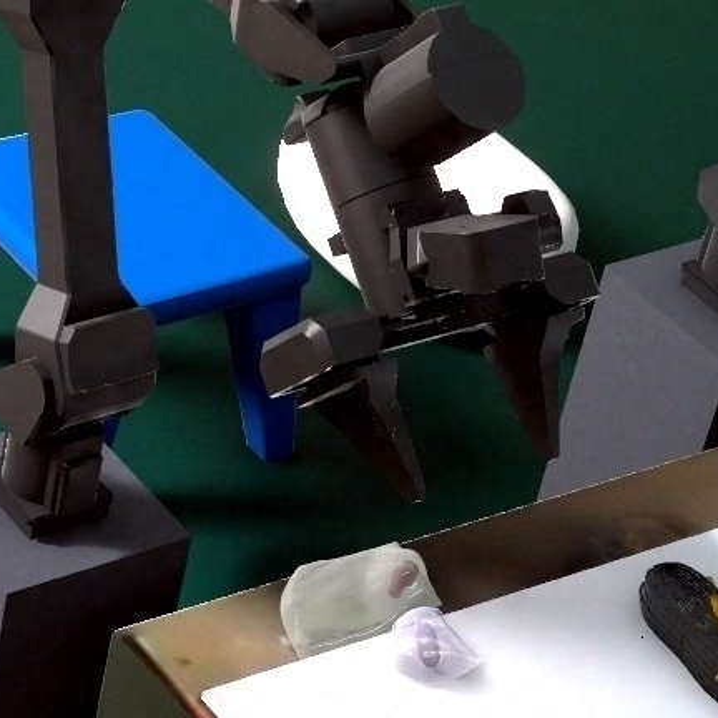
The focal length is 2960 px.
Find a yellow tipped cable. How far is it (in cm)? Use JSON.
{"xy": [695, 597], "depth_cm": 187.0}
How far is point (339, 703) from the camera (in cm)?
178.2
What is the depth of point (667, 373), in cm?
220.9
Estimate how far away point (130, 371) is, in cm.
179.6
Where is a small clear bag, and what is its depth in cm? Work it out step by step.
Position in the image: (439, 657)
Edges: (398, 618), (453, 679)
Apparent size = √((453 - 398)² + (679 - 618)²) = 82 px
Physical size ≈ 5.3 cm
Distance = focal length · physical size / apparent size = 2960 · 5.3 / 82 = 191.3 cm
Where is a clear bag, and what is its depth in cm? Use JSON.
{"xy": [313, 609], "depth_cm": 184.8}
